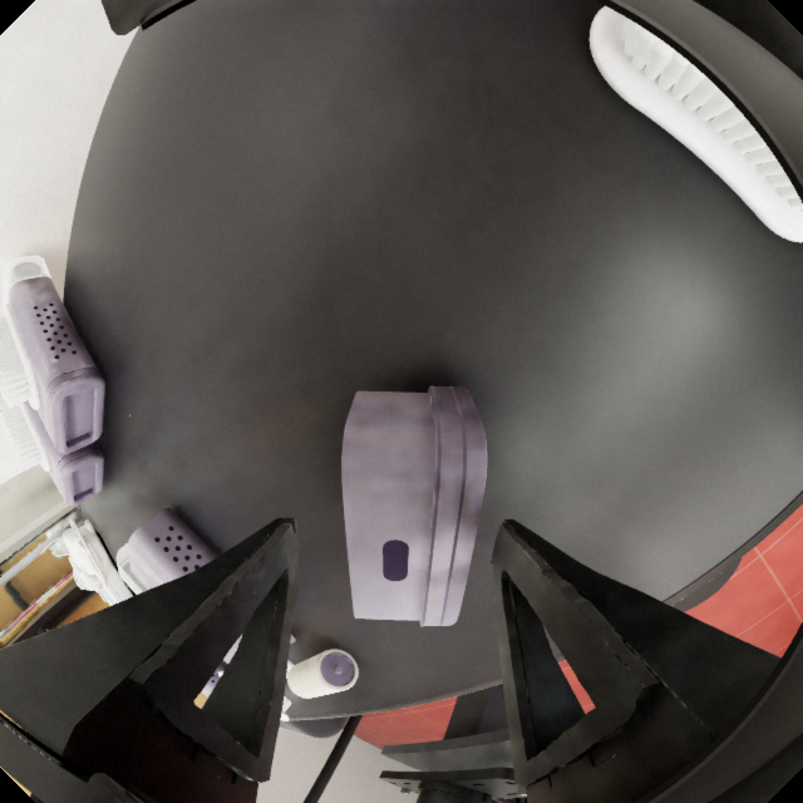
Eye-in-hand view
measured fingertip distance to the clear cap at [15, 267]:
333 mm
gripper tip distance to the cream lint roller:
179 mm
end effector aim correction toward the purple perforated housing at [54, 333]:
Left 232 mm; up 44 mm
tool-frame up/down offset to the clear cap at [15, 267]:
Up 100 mm
